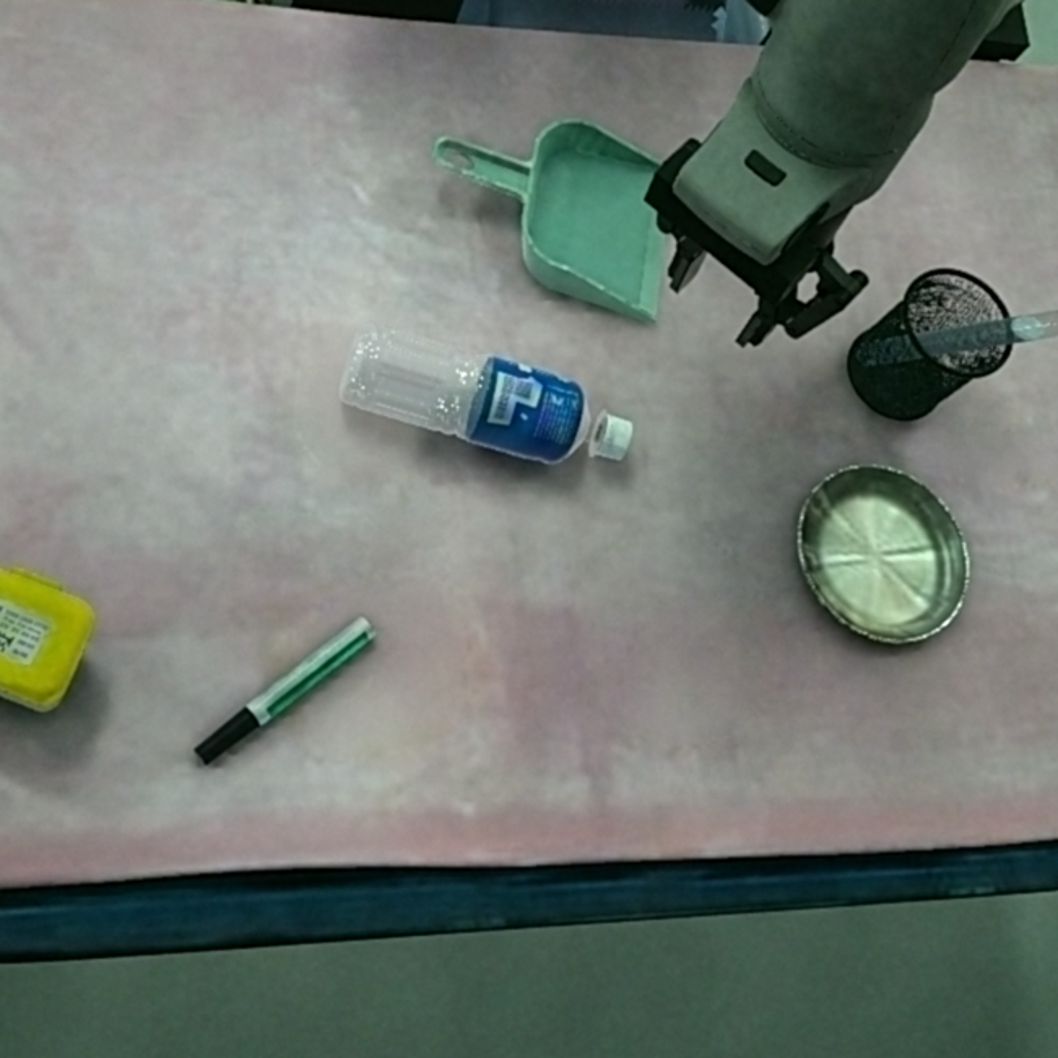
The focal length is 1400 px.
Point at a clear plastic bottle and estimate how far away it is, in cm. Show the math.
Location: (379, 353)
Edges: (463, 438), (488, 354)
Size in the image = √((488 − 463)² + (438 − 354)²) = 88 px
Actual size ≈ 6.2 cm
Distance = focal length × actual size ÷ size in the image = 1400 × 6.2 ÷ 88 = 98.6 cm
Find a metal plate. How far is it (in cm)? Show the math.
Location: (914, 569)
Edges: (815, 486), (950, 621)
Size in the image = √((950 − 815)² + (621 − 486)²) = 191 px
Actual size ≈ 14.0 cm
Distance = focal length × actual size ÷ size in the image = 1400 × 14.0 ÷ 191 = 102.6 cm
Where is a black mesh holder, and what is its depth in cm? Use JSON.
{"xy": [891, 382], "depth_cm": 112.1}
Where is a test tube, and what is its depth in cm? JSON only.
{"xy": [1013, 327], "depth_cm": 102.4}
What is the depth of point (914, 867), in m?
0.99
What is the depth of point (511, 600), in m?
0.99
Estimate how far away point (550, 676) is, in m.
0.98
